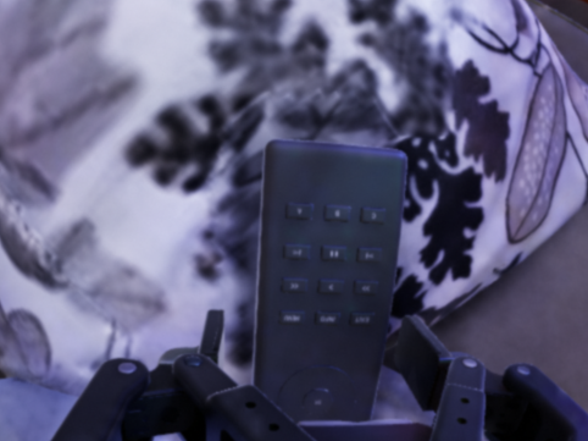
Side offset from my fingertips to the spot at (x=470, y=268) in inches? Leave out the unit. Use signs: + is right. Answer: 2.8
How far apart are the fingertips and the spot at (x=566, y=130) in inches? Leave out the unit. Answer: 6.6
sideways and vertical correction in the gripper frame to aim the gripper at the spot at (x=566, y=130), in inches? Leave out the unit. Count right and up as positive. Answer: 5.5, 3.6
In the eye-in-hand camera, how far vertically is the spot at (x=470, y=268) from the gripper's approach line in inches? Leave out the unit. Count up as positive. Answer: 0.9
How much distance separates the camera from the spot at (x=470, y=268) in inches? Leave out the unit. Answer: 6.6
